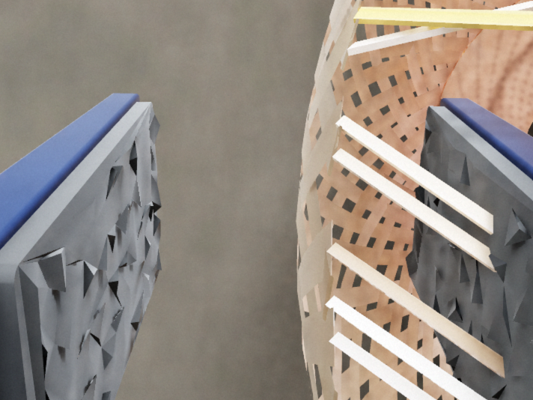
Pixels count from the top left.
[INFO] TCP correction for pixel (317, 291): right 8 mm / down 34 mm
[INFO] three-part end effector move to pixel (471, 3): right 53 mm / up 19 mm / forward 100 mm
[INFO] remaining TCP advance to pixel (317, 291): 34 mm
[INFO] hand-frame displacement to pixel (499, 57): right 63 mm / up 4 mm / forward 103 mm
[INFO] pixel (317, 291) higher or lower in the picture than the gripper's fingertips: lower
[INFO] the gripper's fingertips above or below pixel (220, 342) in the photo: above
